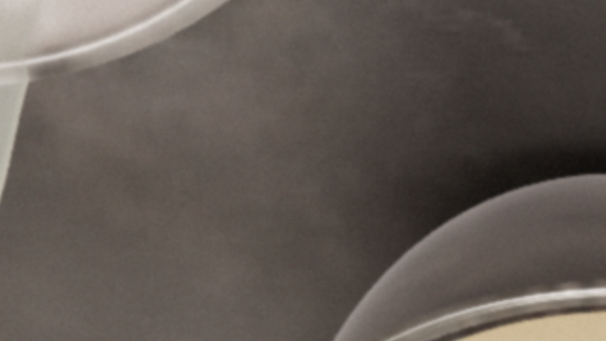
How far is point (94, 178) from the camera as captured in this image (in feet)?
1.452

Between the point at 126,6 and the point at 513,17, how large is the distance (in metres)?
0.120

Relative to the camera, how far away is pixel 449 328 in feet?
1.109

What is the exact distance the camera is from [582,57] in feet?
1.319

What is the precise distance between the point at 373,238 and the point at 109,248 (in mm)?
73

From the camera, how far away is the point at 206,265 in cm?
45.9

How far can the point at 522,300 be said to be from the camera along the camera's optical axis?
33.1 centimetres

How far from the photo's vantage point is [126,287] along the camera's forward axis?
1.533 feet

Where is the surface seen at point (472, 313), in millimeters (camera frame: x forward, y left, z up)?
(335, -34, -29)

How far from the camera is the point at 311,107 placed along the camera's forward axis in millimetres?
421

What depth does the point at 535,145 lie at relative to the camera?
422 millimetres

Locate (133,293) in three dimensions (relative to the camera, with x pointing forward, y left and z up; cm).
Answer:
(46.8, 4.8, -3.5)

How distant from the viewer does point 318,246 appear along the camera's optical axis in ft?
1.479

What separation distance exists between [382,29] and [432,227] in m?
0.065

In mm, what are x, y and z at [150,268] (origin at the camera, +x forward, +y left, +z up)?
(462, 43, -27)
